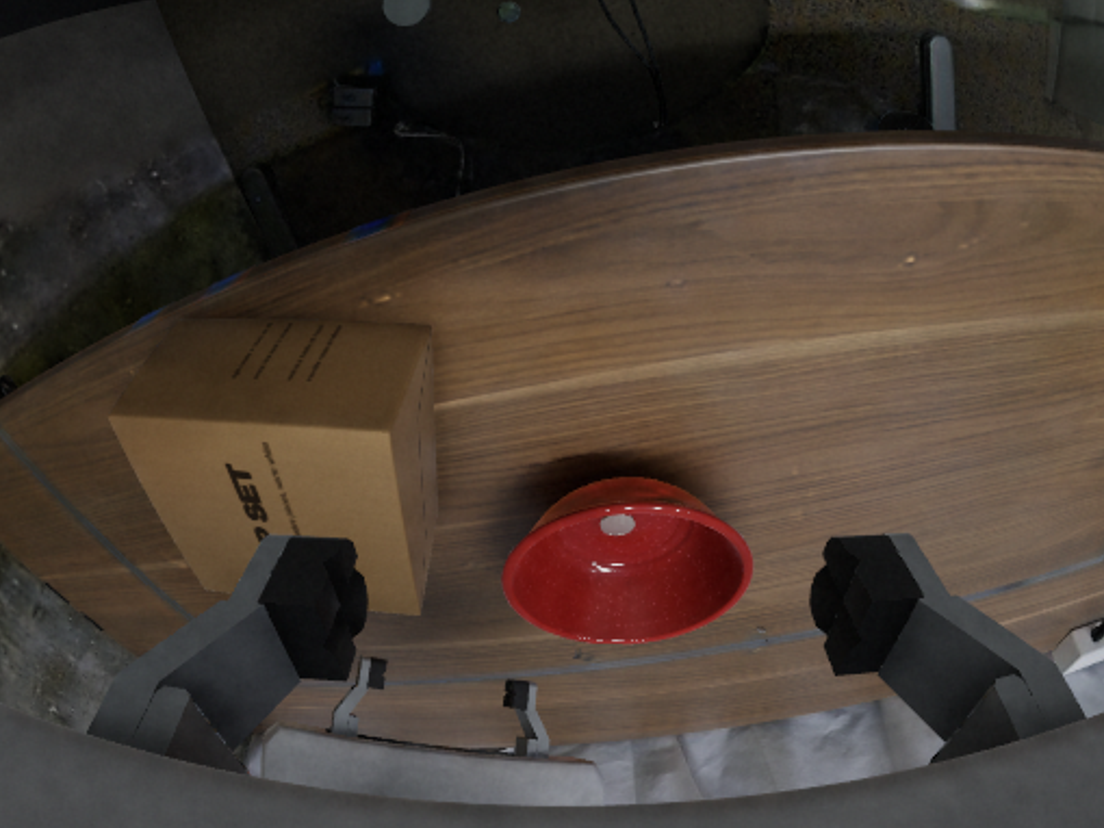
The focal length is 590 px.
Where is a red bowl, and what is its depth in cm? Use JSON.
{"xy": [664, 549], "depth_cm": 42.9}
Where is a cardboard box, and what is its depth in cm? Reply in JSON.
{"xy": [337, 389], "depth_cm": 24.8}
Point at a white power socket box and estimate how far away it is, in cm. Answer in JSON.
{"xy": [1074, 651], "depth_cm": 59.0}
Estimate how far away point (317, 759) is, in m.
0.262
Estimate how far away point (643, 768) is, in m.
0.760
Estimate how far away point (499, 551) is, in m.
0.438
